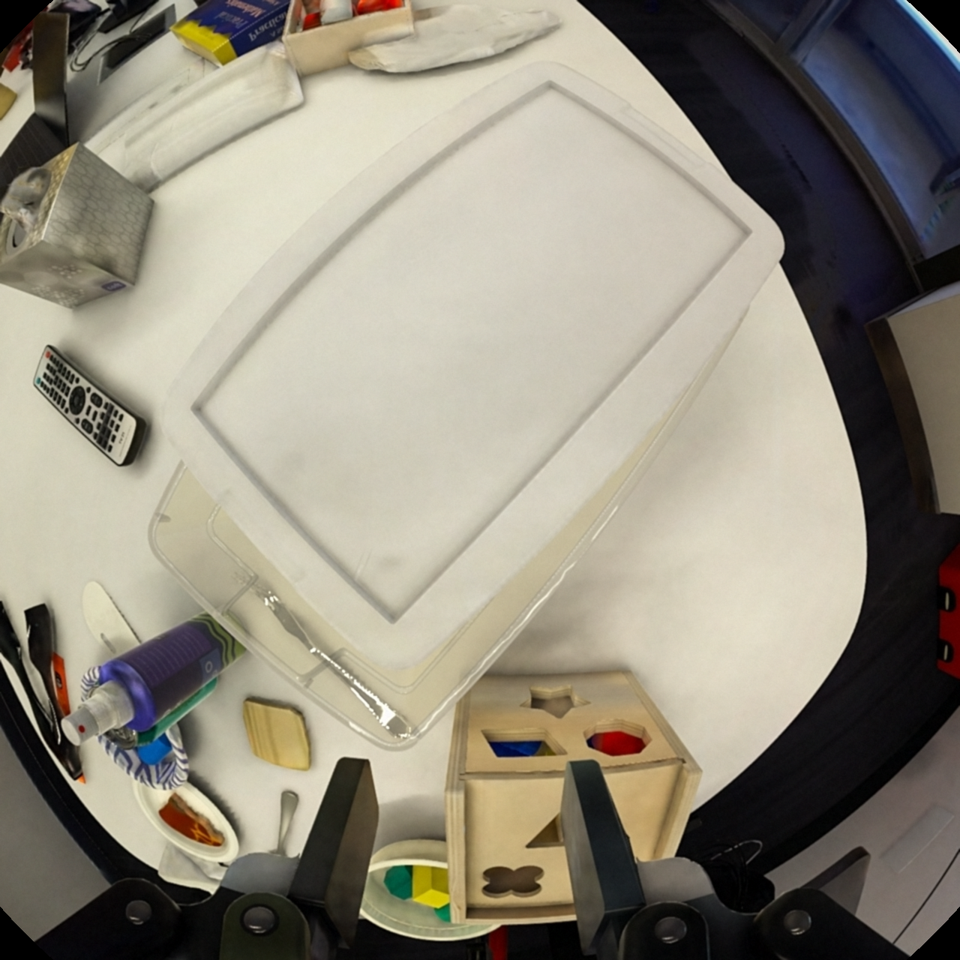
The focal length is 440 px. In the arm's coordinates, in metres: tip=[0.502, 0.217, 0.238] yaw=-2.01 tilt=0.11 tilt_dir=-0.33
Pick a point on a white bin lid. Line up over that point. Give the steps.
White bin lid: pixel (348, 399)
Where the gripper would land: (480, 563)
Offset right in the image ~ -0.061 m
Offset up in the image ~ 0.102 m
Image right, in the arm's axes = (cos(yaw), sin(yaw)) = (cos(-2.01), sin(-2.01)) = (-0.425, -0.905)
Image up, in the arm's axes = (-sin(yaw), cos(yaw)) = (0.905, -0.425)
Move = offset right * image right + offset up * image up = -0.061 * (-0.425, -0.905) + 0.102 * (0.905, -0.425) = (0.118, 0.012) m
Target = tip + move = (0.502, 0.217) + (0.118, 0.012) = (0.620, 0.229) m
Length of the move = sqrt(0.118**2 + 0.012**2) = 0.119 m
Lined up before moving (within 0.02 m)? 0.119 >= 0.02, so no
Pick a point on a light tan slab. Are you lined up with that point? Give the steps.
Light tan slab: pixel (271, 739)
Where the gripper would land: (480, 563)
Offset right in the image ~ -0.190 m
Offset up in the image ~ -0.173 m
Image right, in the arm's axes = (cos(yaw), sin(yaw)) = (cos(-2.01), sin(-2.01)) = (-0.425, -0.905)
Image up, in the arm's axes = (-sin(yaw), cos(yaw)) = (0.905, -0.425)
Move = offset right * image right + offset up * image up = -0.190 * (-0.425, -0.905) + (-0.173) * (0.905, -0.425) = (-0.076, 0.245) m
Target = tip + move = (0.502, 0.217) + (-0.076, 0.245) = (0.426, 0.462) m
Length of the move = sqrt((-0.076)**2 + 0.245**2) = 0.257 m
Lined up (within 0.02 m)? 0.257 >= 0.02, so no
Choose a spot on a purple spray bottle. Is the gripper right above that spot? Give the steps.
Purple spray bottle: pixel (172, 659)
Where the gripper would land: (480, 563)
Offset right in the image ~ -0.204 m
Offset up in the image ~ -0.055 m
Image right, in the arm's axes = (cos(yaw), sin(yaw)) = (cos(-2.01), sin(-2.01)) = (-0.425, -0.905)
Image up, in the arm's axes = (-sin(yaw), cos(yaw)) = (0.905, -0.425)
Move = offset right * image right + offset up * image up = -0.204 * (-0.425, -0.905) + (-0.055) * (0.905, -0.425) = (0.037, 0.208) m
Target = tip + move = (0.502, 0.217) + (0.037, 0.208) = (0.539, 0.425) m
Length of the move = sqrt(0.037**2 + 0.208**2) = 0.211 m
Lined up (within 0.02 m)? 0.211 >= 0.02, so no
